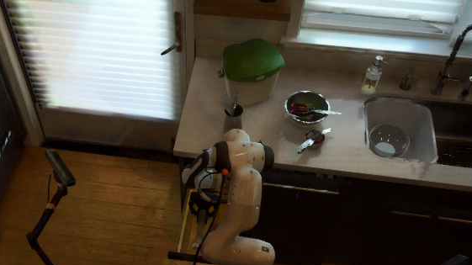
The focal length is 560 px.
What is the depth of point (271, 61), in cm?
249.3
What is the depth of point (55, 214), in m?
3.424
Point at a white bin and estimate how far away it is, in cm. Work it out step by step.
Location: (251, 70)
Endpoints: (222, 59), (275, 83)
Apparent size = √((275 - 222)² + (83 - 59)²) = 58 px
Actual size ≈ 27.4 cm
Distance = focal length × actual size / apparent size = 560 × 27.4 / 58 = 264.6 cm
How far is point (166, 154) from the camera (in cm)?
365.5
